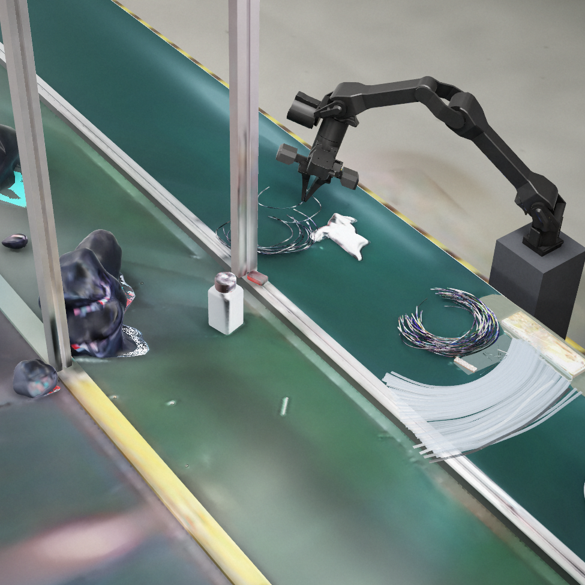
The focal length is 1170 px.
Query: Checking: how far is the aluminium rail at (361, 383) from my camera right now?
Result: 2.2 meters
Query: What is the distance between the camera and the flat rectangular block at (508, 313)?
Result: 2.4 meters
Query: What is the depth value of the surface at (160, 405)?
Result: 2.2 meters
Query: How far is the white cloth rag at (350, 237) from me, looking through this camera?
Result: 2.5 meters
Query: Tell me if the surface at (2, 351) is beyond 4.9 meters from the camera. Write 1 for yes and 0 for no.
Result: 0
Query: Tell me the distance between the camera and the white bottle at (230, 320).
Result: 2.3 meters
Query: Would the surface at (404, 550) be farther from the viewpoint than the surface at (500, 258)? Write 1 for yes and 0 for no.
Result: 0
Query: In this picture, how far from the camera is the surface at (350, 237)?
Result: 2.5 meters
